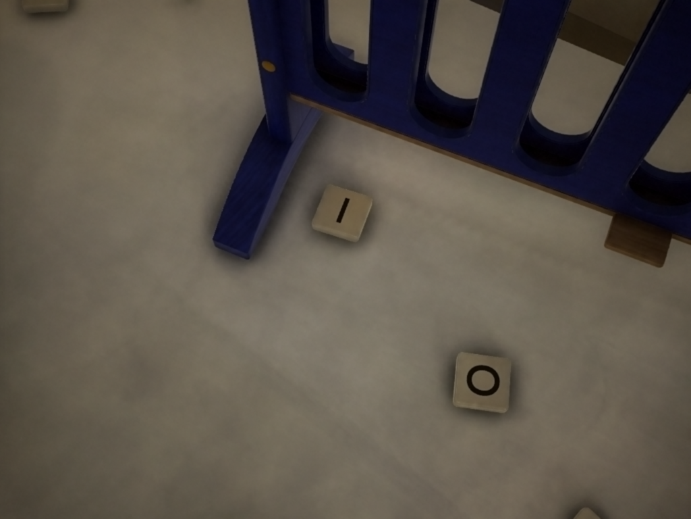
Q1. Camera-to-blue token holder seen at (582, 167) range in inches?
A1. 9.2 inches

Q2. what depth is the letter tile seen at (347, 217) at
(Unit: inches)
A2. 11.7 inches

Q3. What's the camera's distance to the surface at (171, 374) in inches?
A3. 10.9 inches

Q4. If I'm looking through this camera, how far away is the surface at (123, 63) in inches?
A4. 13.1 inches

